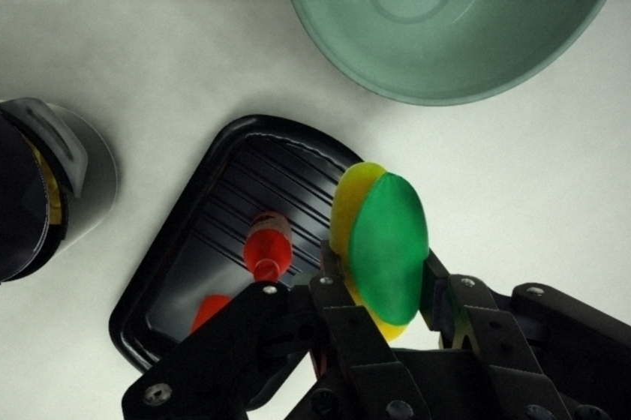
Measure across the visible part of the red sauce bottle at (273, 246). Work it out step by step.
Real size ≈ 3.2 cm
Endpoints: (244, 246), (291, 246)
Apparent size = 291 − 244 = 47 px
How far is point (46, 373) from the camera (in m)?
0.365
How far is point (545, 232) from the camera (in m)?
0.313
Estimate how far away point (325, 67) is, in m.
0.278
